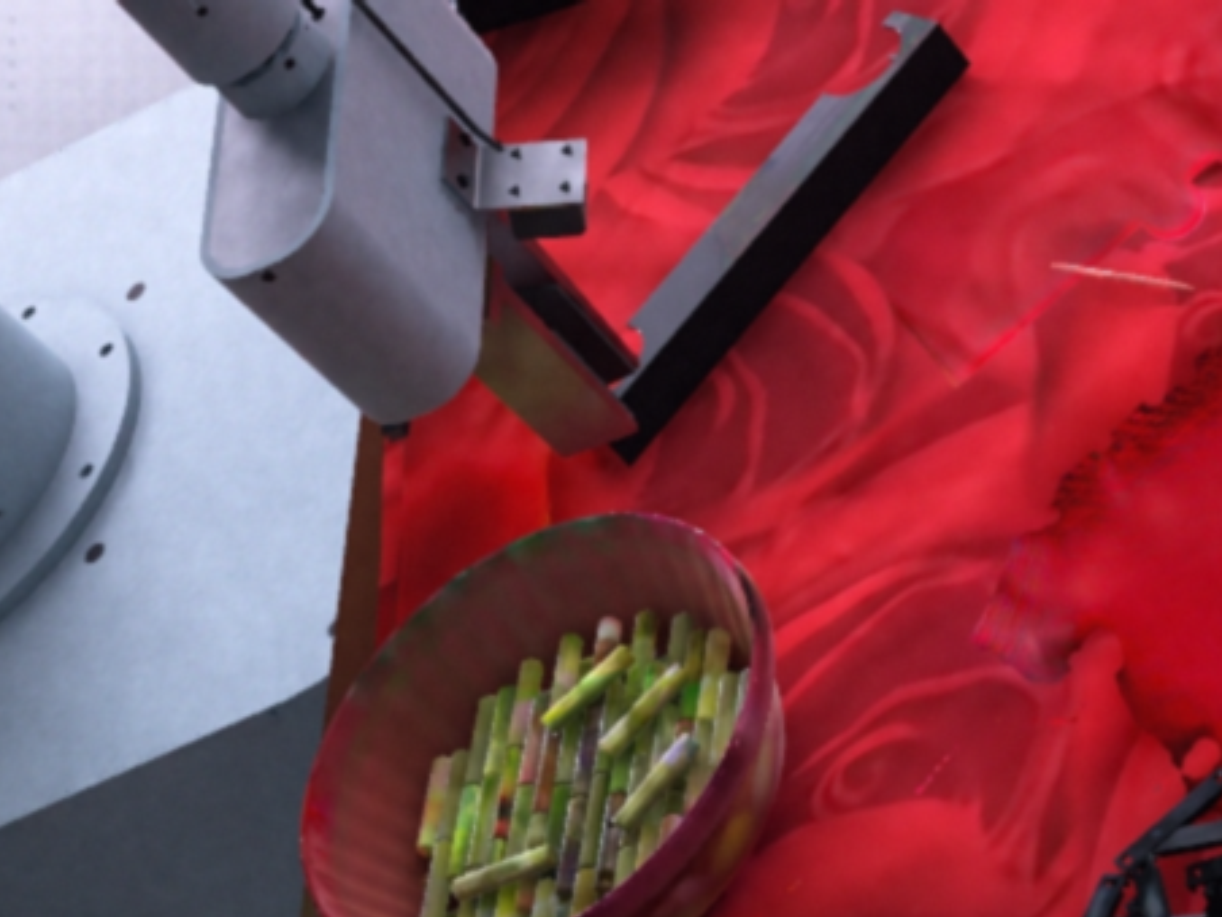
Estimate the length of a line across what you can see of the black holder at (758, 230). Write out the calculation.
True size ≈ 3.6 cm
Edges: (727, 204), (800, 266)
Size in pixels = √((800 − 727)² + (266 − 204)²) = 96 px
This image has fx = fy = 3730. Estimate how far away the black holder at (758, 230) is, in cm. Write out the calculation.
Distance = focal length × true size / size in pixels = 3730 × 3.6 / 96 = 139.9 cm
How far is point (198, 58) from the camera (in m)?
1.107
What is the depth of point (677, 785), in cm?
119.1
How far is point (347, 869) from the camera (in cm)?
122.7
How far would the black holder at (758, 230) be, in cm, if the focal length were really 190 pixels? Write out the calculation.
Distance = focal length × true size / size in pixels = 190 × 3.6 / 96 = 7.1 cm
